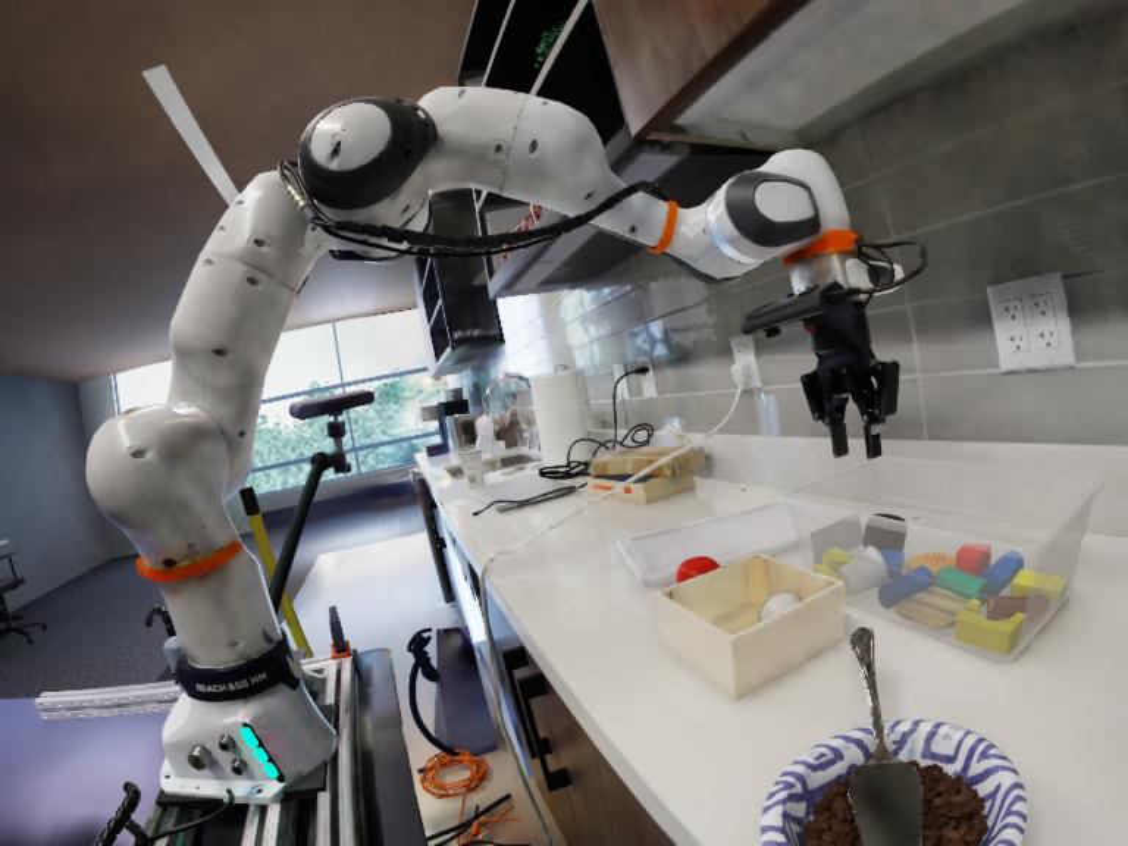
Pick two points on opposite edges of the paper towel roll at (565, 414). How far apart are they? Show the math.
Actual size ≈ 17.4 cm
Edge pixels: (536, 419), (583, 411)
Size in pixels = sqrt((583 - 536)^2 + (419 - 411)^2) = 48 px
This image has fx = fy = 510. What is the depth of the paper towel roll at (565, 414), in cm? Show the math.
Depth = focal length * actual size / size in pixels = 510 * 17.4 / 48 = 184.9 cm
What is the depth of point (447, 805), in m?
1.20
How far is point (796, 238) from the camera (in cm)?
46.1
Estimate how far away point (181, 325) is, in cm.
35.6
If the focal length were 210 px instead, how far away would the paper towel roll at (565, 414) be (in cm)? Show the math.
Depth = focal length * actual size / size in pixels = 210 * 17.4 / 48 = 76.1 cm
